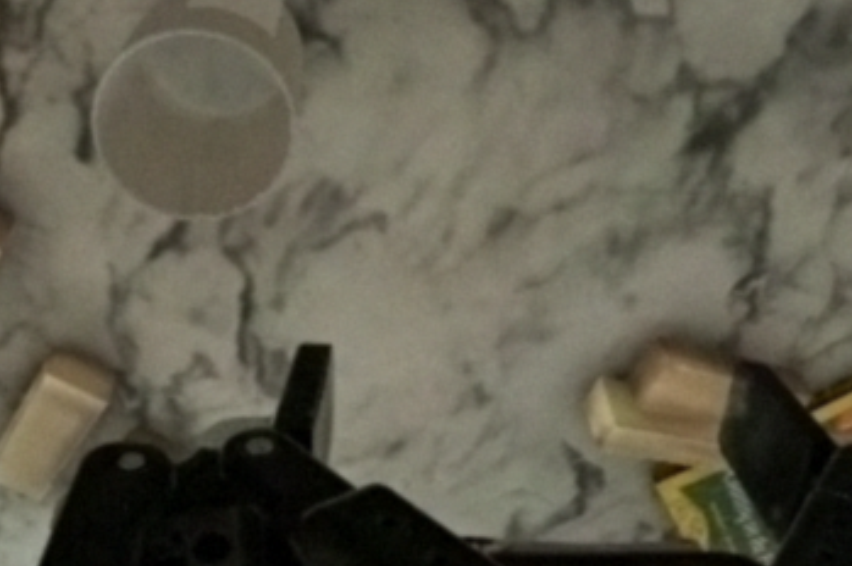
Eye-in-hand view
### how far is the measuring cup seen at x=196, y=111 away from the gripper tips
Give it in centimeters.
Something like 11.4 centimeters.

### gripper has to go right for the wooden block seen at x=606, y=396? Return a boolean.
true

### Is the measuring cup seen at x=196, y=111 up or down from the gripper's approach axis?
It's up.

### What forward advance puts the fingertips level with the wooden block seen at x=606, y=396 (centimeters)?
9.2 centimeters or so.

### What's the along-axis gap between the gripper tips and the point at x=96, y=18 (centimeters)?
Around 4.9 centimeters to go.

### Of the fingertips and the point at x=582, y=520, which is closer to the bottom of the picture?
The point at x=582, y=520 is nearer the bottom of the picture than the fingertips.

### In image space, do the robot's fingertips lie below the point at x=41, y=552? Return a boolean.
False.

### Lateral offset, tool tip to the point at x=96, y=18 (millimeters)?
My estimate is 110 millimeters left.

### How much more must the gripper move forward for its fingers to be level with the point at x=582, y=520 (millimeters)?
132 millimeters from the fingertips.

